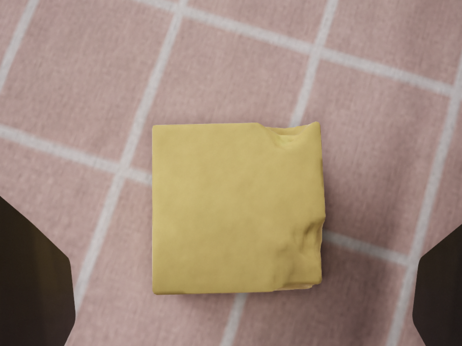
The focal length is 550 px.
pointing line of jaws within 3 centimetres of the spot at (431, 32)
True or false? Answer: False.
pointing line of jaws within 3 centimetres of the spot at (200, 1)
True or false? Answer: False.
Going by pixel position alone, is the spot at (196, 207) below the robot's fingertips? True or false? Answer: False.
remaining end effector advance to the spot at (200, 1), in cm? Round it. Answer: 8 centimetres or so.
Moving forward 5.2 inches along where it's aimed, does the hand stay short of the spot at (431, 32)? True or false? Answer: False.
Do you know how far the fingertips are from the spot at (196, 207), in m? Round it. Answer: That's about 0.02 metres.
